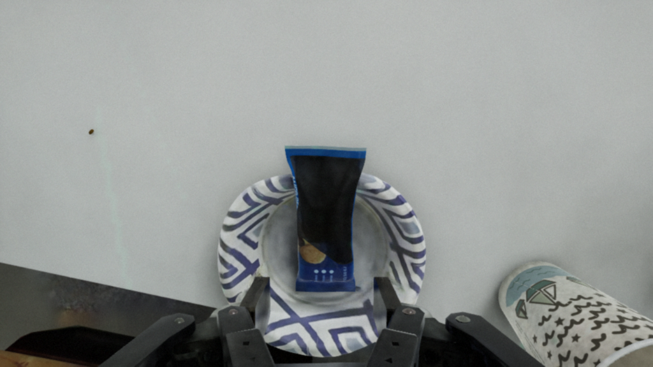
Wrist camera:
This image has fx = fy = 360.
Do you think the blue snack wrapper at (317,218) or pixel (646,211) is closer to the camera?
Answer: The blue snack wrapper at (317,218)
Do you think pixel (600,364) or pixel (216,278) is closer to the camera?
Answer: Pixel (600,364)
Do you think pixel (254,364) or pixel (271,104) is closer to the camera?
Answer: Pixel (254,364)
